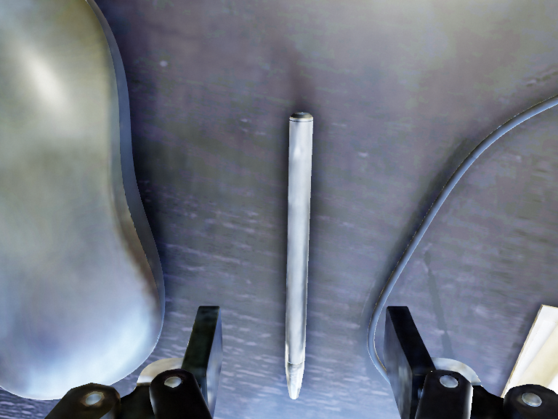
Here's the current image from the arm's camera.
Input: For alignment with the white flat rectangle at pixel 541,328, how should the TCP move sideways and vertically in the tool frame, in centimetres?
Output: right by 11.2 and down by 3.2
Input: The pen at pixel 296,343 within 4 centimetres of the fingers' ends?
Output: Nope
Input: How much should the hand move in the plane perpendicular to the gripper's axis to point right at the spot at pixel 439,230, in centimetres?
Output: right by 6.2 and up by 1.5
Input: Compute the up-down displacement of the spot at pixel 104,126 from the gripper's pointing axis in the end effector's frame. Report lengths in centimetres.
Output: up by 6.7
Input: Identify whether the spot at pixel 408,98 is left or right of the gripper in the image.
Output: right
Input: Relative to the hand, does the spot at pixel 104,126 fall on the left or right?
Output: left
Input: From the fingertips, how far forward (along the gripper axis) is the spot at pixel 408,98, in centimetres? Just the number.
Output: 5.1
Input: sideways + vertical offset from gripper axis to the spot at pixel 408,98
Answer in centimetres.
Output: right by 4.3 and up by 7.1
